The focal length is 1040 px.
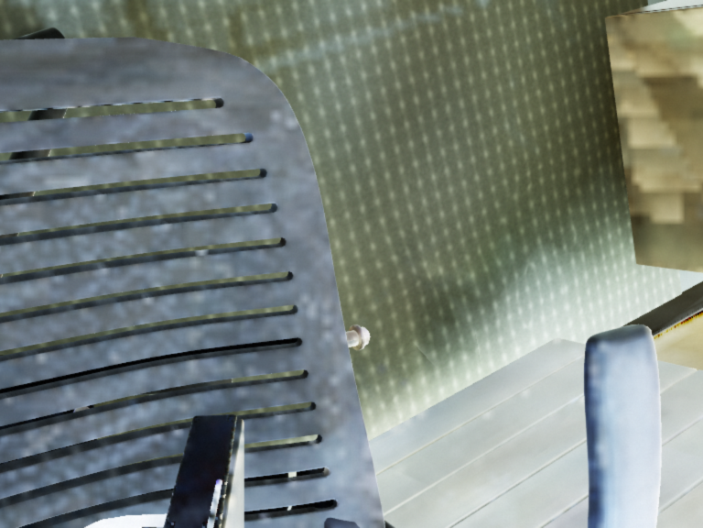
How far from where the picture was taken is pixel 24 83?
629 mm

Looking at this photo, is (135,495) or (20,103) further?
(135,495)

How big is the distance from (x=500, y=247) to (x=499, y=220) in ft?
0.134

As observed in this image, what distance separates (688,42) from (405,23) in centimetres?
40.1

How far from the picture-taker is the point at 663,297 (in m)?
1.769

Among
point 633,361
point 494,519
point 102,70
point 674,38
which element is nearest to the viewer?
point 633,361

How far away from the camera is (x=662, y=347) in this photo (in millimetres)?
1602

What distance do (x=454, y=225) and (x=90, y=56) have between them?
34.70 inches

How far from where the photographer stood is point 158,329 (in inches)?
28.68

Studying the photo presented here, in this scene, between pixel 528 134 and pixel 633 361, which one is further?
pixel 528 134

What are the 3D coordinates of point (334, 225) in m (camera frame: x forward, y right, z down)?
(1.354, -0.022, -0.050)

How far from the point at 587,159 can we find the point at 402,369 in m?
0.464

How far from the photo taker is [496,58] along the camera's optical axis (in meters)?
1.490

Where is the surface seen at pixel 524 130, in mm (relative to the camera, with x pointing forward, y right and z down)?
(1537, 255, -197)

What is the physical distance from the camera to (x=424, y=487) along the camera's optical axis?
1114 millimetres

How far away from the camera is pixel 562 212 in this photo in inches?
63.12

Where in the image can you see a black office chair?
(43, 465)

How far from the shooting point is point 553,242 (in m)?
1.598
